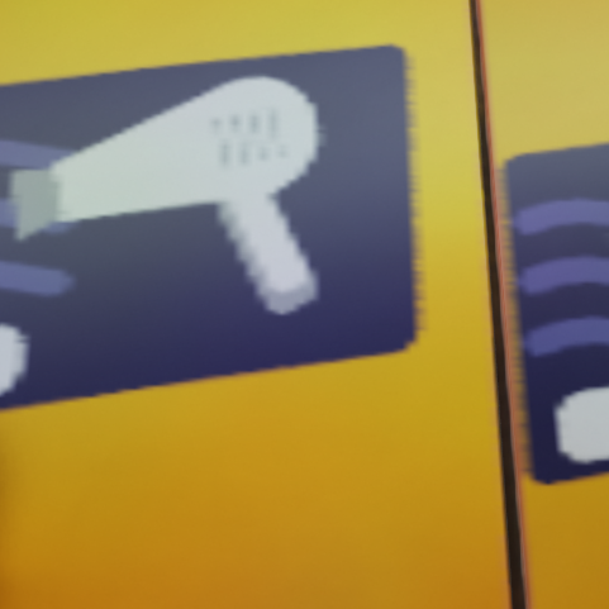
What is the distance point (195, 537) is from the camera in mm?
94

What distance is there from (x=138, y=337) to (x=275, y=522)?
20 millimetres

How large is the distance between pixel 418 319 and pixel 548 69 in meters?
0.031

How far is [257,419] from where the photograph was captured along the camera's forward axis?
0.099m

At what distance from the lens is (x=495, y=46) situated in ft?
0.381

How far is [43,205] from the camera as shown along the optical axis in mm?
105

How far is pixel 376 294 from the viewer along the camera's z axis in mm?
104

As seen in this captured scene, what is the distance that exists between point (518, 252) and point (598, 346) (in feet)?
0.037

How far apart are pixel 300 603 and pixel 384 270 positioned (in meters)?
0.031

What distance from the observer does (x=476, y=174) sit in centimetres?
11.0

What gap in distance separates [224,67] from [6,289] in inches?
1.17

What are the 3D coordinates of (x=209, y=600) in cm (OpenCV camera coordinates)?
(-0.8, 2.4, 9.3)

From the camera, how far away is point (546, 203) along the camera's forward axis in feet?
0.359

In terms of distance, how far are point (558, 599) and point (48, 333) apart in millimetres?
48

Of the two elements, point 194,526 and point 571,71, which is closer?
point 194,526

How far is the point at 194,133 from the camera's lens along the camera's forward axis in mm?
109

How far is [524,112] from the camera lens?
11.3 cm

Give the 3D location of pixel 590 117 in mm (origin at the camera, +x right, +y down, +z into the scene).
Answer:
(28, -18, 114)

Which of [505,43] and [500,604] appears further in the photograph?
[505,43]

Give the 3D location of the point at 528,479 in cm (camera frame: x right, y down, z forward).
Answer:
(1.9, 1.5, 9.9)
